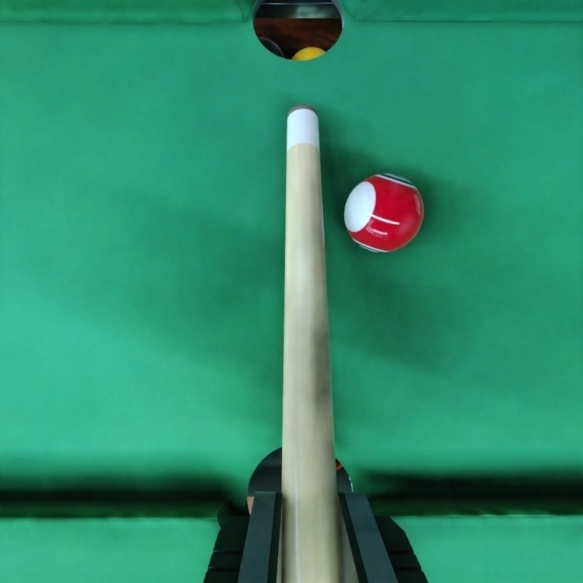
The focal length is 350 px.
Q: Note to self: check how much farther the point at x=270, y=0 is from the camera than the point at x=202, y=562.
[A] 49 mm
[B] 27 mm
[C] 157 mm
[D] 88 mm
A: A
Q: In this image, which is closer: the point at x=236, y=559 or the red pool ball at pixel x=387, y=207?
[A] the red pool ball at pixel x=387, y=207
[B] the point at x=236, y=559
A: B
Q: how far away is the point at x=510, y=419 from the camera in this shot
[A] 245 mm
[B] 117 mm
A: B
